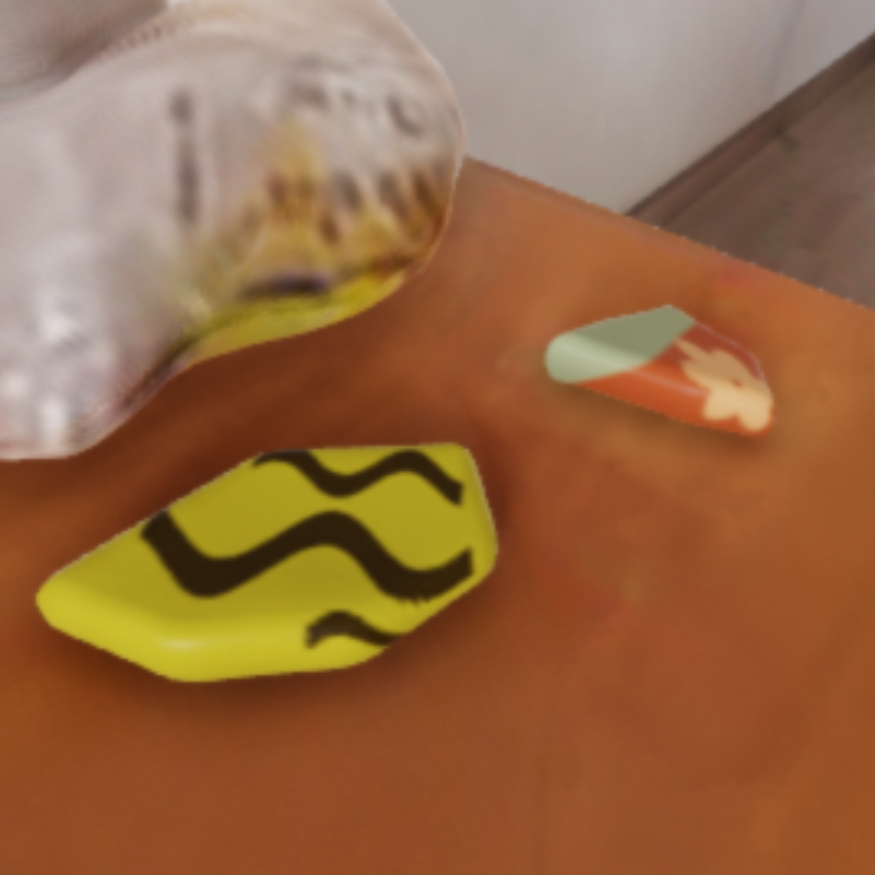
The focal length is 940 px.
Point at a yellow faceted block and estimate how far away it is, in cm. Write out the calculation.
Pixel: (149, 601)
Edges: (43, 585), (497, 541)
Span in the image = sqrt((497 - 43)^2 + (585 - 541)^2) = 456 px
Actual span ≈ 7.2 cm
Depth = focal length * actual span / span in the image = 940 * 7.2 / 456 = 14.8 cm
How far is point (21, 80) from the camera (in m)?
0.20
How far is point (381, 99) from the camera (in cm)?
20.6
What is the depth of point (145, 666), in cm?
14.4
